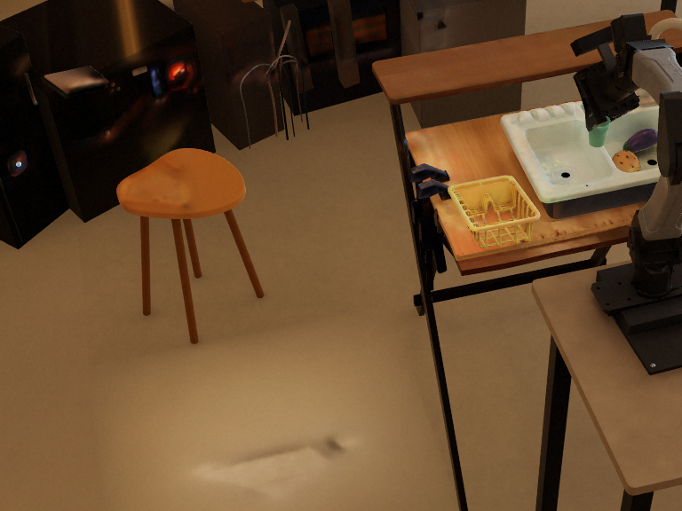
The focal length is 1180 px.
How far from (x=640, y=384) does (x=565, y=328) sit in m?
0.170

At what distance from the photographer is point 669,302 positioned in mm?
2048

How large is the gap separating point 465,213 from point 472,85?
303 millimetres

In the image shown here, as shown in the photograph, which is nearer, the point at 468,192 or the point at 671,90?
the point at 671,90

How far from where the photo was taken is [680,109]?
5.686 ft

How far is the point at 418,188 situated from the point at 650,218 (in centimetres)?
49.7

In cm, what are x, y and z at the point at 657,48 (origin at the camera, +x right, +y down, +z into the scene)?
(51.5, -33.7, 192.1)

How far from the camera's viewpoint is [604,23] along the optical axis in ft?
8.287

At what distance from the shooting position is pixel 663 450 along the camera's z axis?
6.129 ft

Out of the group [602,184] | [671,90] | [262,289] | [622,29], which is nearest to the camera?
[671,90]

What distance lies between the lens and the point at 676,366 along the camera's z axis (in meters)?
1.973

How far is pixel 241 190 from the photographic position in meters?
2.820

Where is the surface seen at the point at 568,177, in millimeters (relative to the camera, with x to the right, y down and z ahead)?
(439, -150, 2278)

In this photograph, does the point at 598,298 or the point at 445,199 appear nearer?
the point at 598,298

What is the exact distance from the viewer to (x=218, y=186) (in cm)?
283.5

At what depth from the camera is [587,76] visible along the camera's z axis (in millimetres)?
2090

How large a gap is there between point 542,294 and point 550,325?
0.071 metres

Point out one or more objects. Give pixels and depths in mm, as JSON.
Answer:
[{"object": "yellow dish rack", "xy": [467, 192], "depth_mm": 2256}, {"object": "stool", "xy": [170, 186], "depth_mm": 2846}]
